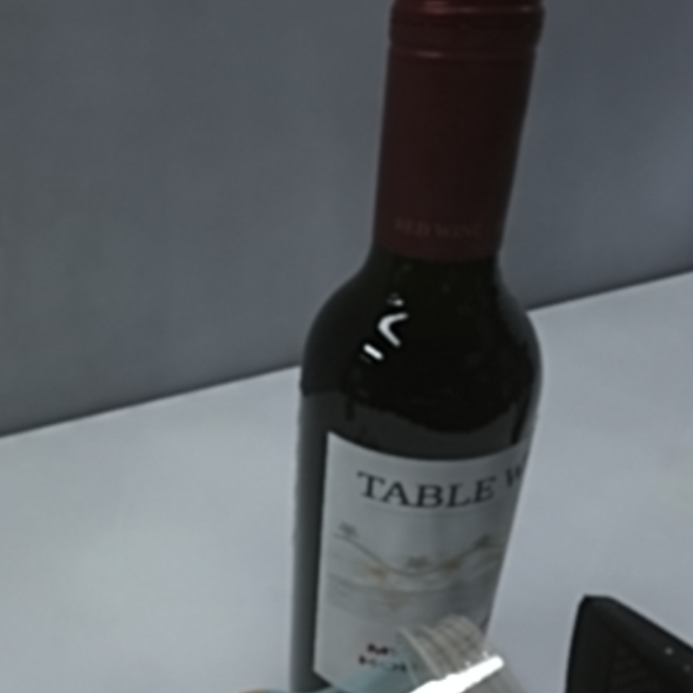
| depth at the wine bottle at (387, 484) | 0.170 m |
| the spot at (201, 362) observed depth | 0.443 m |
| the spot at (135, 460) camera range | 0.377 m |
